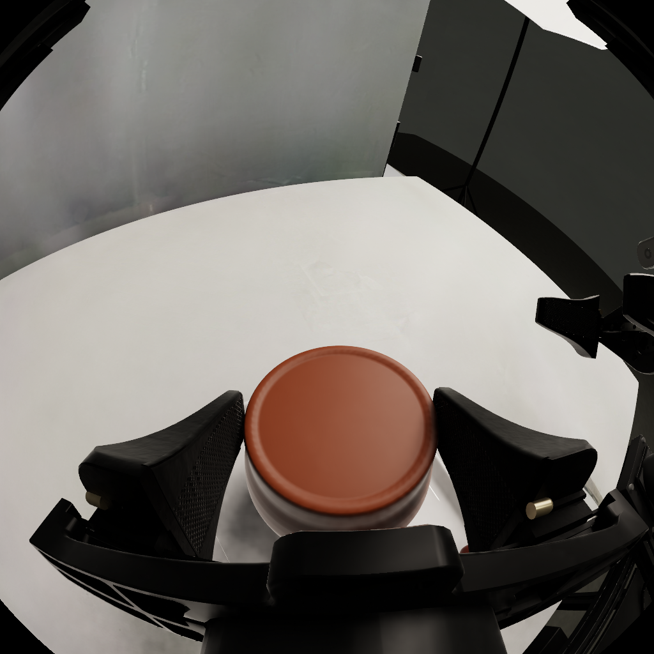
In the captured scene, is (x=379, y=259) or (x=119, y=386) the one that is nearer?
(x=119, y=386)

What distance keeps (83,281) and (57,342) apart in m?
0.10

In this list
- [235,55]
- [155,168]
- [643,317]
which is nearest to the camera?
[643,317]

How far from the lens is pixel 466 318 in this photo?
33.7 centimetres

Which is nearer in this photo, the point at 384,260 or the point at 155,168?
the point at 384,260

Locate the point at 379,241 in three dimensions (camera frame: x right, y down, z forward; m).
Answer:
(0.076, -0.123, 0.408)

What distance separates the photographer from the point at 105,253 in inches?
12.36

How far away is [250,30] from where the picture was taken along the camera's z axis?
0.31m

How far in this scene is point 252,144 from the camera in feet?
1.67

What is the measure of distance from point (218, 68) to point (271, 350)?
0.50 meters

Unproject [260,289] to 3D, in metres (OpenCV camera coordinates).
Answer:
(-0.072, -0.041, 0.312)

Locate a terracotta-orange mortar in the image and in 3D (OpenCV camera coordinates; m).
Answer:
[339, 438], at (0.005, 0.043, 0.107)

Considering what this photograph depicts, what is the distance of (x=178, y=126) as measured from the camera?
39.3 centimetres

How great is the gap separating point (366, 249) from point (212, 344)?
241 millimetres

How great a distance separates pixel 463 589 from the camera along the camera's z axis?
0.97 inches

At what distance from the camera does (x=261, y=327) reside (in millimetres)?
280

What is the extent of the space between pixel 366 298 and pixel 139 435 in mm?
267

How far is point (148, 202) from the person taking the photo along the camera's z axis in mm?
465
